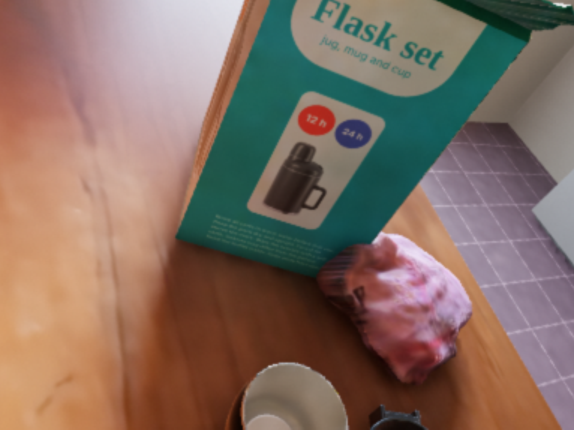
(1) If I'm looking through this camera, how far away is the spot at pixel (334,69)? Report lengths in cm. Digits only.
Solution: 35.6
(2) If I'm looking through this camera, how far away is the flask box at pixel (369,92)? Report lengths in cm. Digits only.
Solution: 36.7
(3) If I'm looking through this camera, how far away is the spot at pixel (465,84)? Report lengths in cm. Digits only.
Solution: 35.8
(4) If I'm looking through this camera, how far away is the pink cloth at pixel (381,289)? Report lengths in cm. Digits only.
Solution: 46.5
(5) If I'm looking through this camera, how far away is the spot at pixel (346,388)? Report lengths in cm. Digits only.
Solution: 45.1
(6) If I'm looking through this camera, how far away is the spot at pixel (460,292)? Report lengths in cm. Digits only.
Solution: 51.4
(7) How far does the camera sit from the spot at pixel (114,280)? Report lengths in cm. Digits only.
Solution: 43.6
